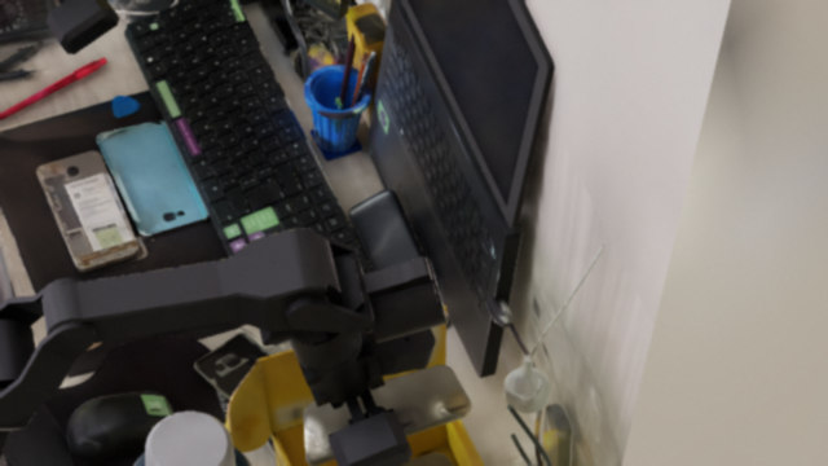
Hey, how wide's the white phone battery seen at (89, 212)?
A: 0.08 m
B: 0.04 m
B
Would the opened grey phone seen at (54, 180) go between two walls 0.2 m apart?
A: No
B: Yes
B
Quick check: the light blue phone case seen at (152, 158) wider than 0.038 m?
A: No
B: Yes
B
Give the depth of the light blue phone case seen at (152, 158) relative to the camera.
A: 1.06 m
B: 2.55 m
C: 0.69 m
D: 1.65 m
B
